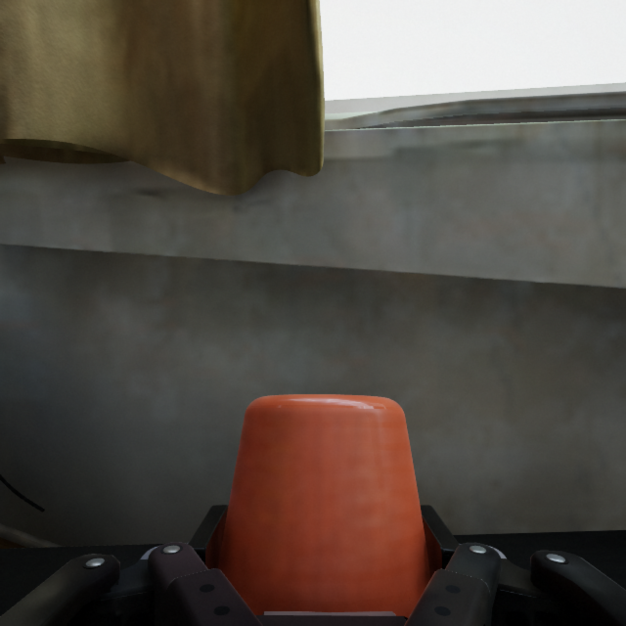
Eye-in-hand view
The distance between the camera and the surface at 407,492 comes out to 137 mm.
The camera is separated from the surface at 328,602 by 116 mm.
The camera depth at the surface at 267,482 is 132 mm.
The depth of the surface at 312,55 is 319 mm.
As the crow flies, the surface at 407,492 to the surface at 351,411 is 31 mm.
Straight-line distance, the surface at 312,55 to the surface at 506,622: 339 mm.
